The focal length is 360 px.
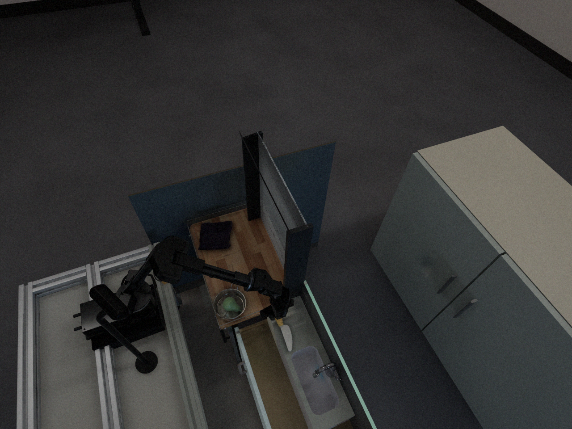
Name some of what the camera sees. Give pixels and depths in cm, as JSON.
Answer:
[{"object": "purple folded cloth", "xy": [208, 232], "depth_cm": 121.9}]

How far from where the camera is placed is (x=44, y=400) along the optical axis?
3.138 ft

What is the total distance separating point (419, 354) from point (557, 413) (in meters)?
0.565

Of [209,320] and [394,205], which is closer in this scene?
[394,205]

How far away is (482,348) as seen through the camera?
1.197m

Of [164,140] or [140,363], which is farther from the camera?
[164,140]

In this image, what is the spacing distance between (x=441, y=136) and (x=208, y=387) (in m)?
2.031

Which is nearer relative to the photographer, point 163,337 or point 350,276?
point 163,337

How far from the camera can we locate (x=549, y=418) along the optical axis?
1.015m

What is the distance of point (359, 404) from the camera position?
84.4 centimetres

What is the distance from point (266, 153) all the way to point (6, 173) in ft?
6.186

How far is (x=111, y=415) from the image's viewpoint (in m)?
0.917

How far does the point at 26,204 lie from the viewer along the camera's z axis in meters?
1.905

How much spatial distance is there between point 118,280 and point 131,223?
2.479 feet

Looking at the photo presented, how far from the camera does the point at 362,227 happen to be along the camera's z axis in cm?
189.6

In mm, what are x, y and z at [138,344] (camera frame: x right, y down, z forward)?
(-436, 383, 1051)

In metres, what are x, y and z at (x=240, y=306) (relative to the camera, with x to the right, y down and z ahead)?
(-0.138, 0.279, 1.077)

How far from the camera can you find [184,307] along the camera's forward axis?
5.252 ft
